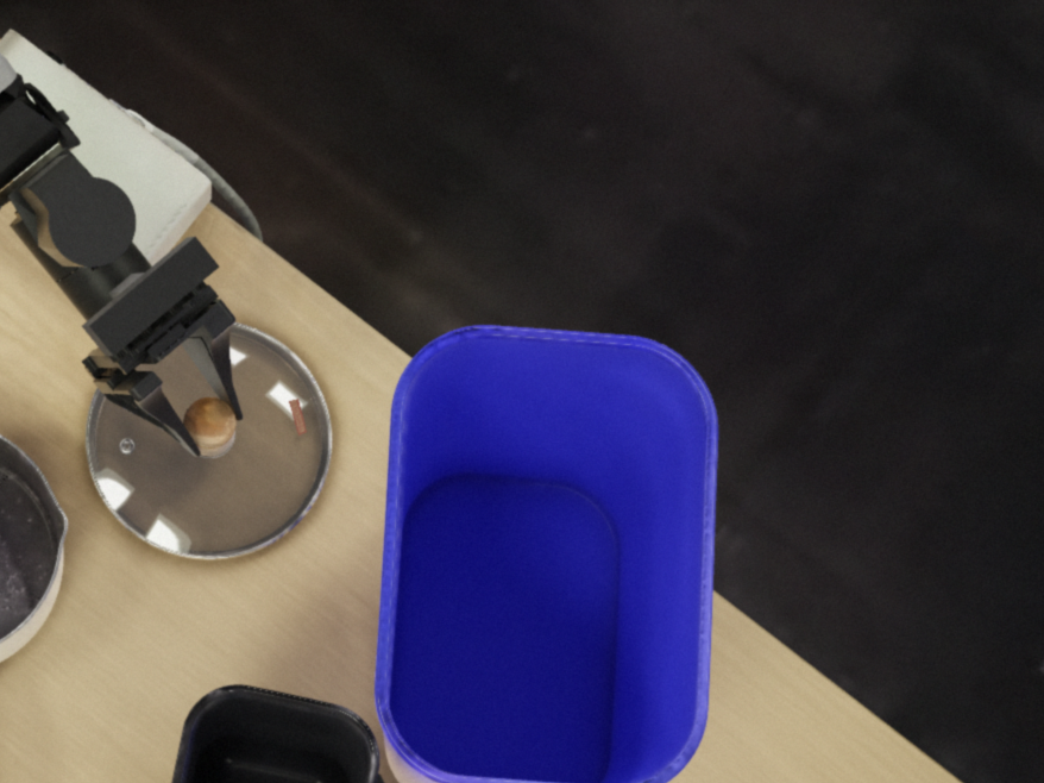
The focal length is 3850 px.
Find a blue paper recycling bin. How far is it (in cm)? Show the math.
Location: (586, 443)
Endpoints: (381, 564), (713, 584)
Span in the image = sqrt((713 - 381)^2 + (584 - 564)^2) = 333 px
Physical span: about 20.3 cm
Depth = focal length * physical span / span in the image = 3850 * 20.3 / 333 = 234.7 cm
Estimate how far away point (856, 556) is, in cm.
344.2
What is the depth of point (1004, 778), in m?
3.410
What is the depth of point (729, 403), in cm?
346.3
